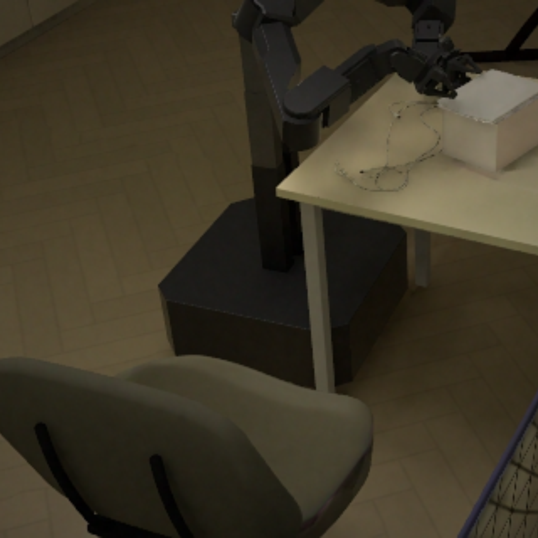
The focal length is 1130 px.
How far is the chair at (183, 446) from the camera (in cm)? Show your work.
Actual span ≈ 72.5 cm
Opposite edges: (12, 446), (372, 446)
Span in the image = 372 − 12 = 360 px
Distance = focal length × actual span ÷ span in the image = 1130 × 72.5 ÷ 360 = 227.6 cm
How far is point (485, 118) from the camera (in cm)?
268.4
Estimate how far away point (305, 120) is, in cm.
246.8
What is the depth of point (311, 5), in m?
2.860
